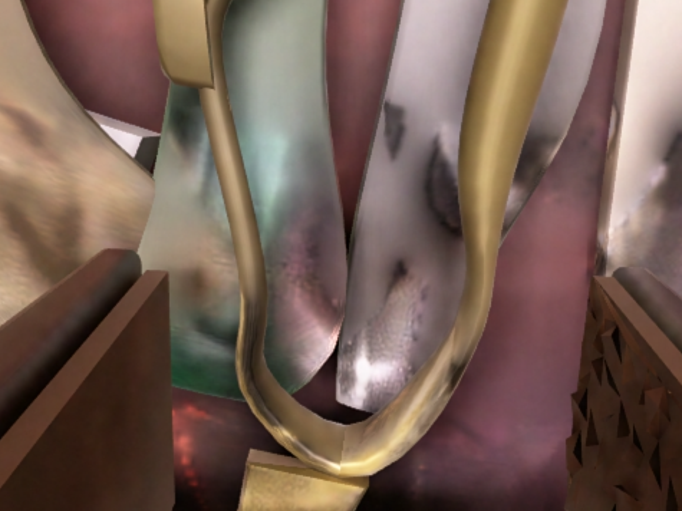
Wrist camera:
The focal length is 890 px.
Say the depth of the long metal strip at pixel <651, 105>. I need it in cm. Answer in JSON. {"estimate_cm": 11.4}
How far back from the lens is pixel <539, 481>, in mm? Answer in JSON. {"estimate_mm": 133}
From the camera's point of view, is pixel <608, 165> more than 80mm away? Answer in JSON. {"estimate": true}
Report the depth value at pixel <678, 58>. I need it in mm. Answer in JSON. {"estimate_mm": 112}
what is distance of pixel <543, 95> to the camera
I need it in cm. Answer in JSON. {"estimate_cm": 10.7}
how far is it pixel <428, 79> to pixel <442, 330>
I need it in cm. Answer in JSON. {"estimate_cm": 3.2}
